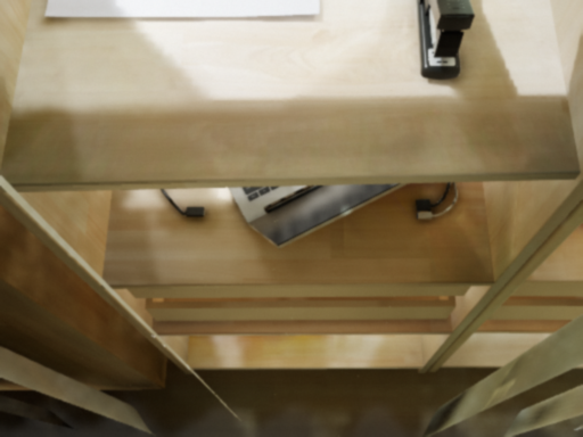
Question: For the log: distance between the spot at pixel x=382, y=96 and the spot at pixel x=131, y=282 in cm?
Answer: Roughly 48.8 cm

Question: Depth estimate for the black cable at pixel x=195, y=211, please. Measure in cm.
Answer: Roughly 100.3 cm

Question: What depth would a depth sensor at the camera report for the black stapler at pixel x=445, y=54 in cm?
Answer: Roughly 65.8 cm

